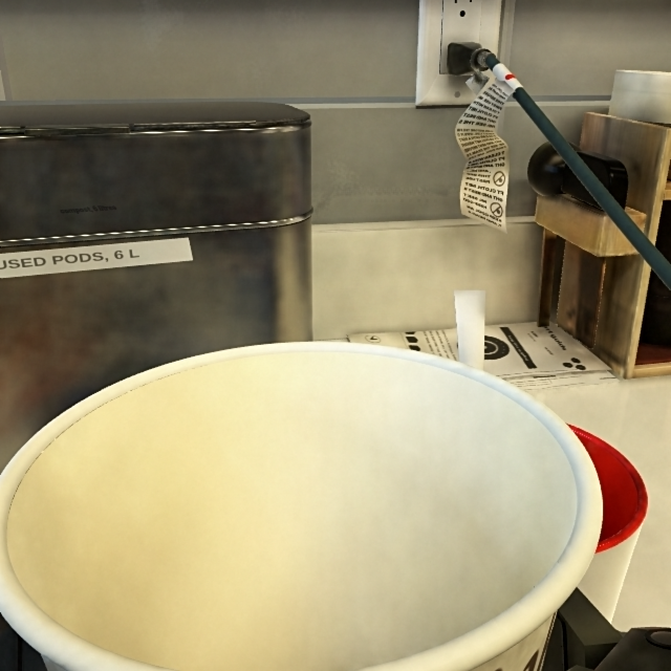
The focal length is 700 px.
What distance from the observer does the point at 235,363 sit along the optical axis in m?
0.144

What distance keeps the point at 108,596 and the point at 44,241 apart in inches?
9.94

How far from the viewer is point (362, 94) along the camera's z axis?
58.3 cm

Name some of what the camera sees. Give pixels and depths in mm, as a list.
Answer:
- long white strip (472, 340): 291 mm

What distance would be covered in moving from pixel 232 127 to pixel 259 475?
0.245 m

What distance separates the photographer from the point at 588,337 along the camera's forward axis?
0.570m

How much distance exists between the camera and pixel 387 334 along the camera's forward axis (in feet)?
2.117

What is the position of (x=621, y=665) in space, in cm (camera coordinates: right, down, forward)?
(3.2, 3.7, 7.9)

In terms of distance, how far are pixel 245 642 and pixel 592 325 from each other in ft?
1.534

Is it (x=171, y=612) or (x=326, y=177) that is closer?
(x=171, y=612)

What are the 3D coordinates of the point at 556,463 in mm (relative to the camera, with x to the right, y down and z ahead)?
(35, 20, 110)

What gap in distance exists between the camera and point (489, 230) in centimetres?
63.0

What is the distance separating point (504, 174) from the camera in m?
0.560

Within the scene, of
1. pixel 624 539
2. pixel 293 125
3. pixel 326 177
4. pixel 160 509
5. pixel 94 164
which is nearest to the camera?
pixel 160 509

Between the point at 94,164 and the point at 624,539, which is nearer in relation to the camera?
the point at 624,539

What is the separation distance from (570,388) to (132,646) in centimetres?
47.9

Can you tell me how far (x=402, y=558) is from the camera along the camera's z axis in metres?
0.153

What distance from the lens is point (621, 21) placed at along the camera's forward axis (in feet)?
1.970
